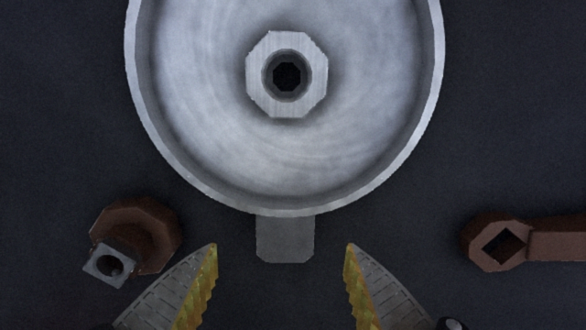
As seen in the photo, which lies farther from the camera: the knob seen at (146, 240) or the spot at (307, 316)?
I'd go with the spot at (307, 316).
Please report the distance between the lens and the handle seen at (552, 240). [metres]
0.137 m from the camera.
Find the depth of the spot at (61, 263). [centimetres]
Its depth is about 15.3 cm.
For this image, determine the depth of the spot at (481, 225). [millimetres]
It's 142 mm away.
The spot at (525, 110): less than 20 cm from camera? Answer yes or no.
yes
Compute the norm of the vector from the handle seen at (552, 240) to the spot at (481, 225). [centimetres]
Around 3.4 cm.
